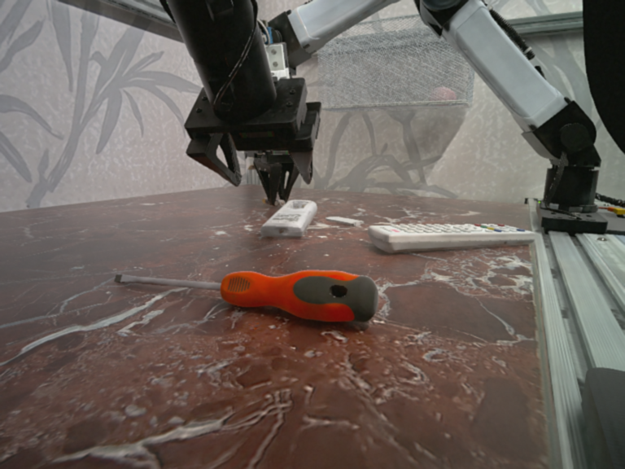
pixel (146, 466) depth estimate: 130 millimeters.
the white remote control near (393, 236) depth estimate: 386 millimeters.
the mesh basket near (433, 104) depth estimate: 845 millimeters.
